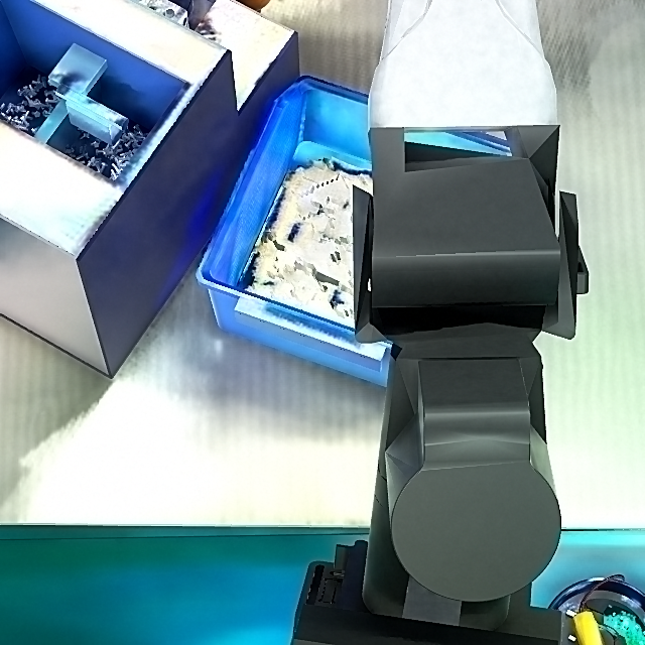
the yellow battery at (583, 620) to pixel (483, 129) straight line - 27.4 cm
the yellow battery at (583, 620) camera depth - 92.3 cm
pixel (186, 383) camera distance - 98.2 cm
estimated depth of pixel (569, 257) - 73.3 cm
nearer the camera, pixel (511, 23) or pixel (52, 313) - Pixel (511, 23)
